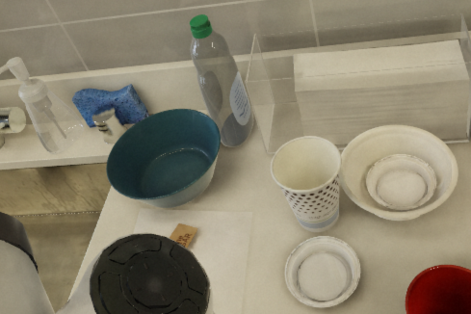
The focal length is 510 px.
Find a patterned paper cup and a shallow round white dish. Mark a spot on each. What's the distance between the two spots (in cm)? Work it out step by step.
Patterned paper cup: at (310, 172), depth ≈ 70.5 cm
Shallow round white dish: at (312, 274), depth ≈ 64.5 cm
Gap in the image plane ≈ 12.0 cm
Depth gap = 70.5 - 64.5 = 6.0 cm
Straight-line distance = √(gap in the image plane² + depth gap²) = √(12.0² + 6.0²) = 13.4 cm
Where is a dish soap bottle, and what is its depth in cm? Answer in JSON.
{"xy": [222, 101], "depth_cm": 76.0}
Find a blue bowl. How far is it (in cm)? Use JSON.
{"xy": [164, 169], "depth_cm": 82.5}
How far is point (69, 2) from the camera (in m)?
0.791
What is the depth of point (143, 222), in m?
0.753
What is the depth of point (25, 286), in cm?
30.8
